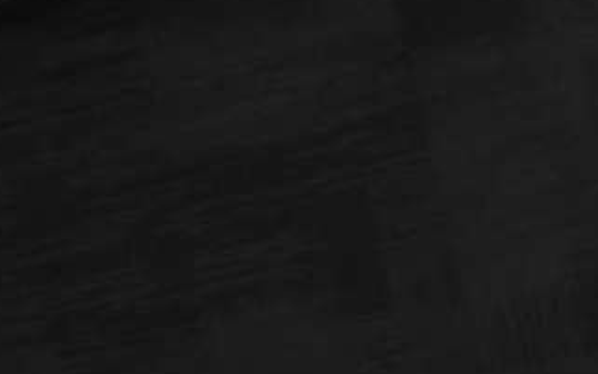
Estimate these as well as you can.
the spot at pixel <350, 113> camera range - 1.32 meters
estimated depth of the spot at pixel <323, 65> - 1.32 meters
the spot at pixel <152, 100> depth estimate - 1.31 meters
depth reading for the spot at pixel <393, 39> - 1.32 meters
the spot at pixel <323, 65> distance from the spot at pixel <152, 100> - 0.21 meters
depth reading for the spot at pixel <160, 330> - 1.33 meters
